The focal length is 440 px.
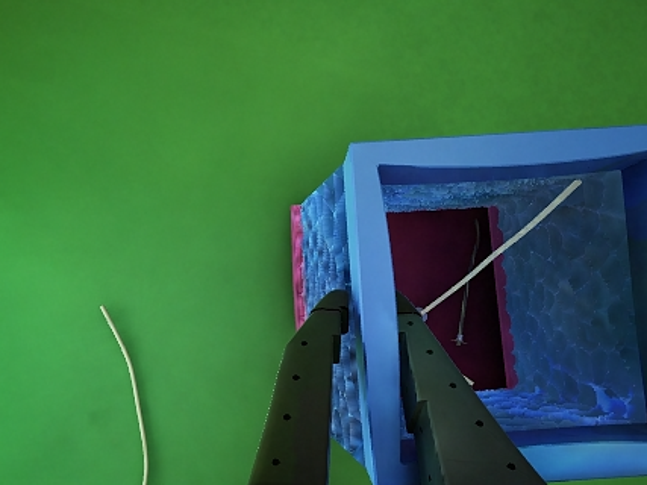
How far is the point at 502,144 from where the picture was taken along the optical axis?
119 millimetres

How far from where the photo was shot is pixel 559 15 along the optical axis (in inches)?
12.69

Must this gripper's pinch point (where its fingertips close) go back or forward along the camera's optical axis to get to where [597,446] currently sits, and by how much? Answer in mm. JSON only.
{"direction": "back", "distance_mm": 21}

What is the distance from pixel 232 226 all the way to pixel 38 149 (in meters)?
0.119

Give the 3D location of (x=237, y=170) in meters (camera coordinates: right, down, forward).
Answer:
(-0.053, -0.044, 0.269)

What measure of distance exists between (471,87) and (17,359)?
324 millimetres

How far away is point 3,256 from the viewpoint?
239mm

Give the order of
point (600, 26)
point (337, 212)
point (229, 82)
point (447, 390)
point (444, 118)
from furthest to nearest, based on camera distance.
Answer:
point (600, 26) → point (444, 118) → point (229, 82) → point (337, 212) → point (447, 390)

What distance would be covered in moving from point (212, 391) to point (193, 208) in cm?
10.8

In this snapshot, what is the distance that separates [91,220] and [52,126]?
2.34 inches

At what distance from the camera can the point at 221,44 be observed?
27.4 cm

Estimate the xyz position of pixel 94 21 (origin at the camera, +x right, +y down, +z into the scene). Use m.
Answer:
(-0.137, -0.132, 0.260)

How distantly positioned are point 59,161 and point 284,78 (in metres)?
0.143

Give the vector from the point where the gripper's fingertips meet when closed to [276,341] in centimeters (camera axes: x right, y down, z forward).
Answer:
(-2.9, 4.5, 13.0)

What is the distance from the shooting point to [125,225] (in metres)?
0.253

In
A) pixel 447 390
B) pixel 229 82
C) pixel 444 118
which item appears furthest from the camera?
pixel 444 118

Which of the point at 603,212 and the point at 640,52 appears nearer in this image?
the point at 603,212

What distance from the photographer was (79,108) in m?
0.254

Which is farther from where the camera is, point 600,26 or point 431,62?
point 600,26

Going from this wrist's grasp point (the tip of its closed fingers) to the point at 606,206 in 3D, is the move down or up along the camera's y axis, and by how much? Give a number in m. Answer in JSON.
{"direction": "up", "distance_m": 0.027}

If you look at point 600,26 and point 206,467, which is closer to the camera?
point 206,467

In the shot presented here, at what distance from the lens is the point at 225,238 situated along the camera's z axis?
26.4 centimetres

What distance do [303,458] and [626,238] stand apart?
0.386ft

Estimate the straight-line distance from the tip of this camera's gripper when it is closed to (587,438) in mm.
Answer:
78

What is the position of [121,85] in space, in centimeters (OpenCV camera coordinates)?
(-12.1, -9.4, 26.0)

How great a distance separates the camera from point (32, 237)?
24.3cm

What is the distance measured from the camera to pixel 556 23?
1.055 feet
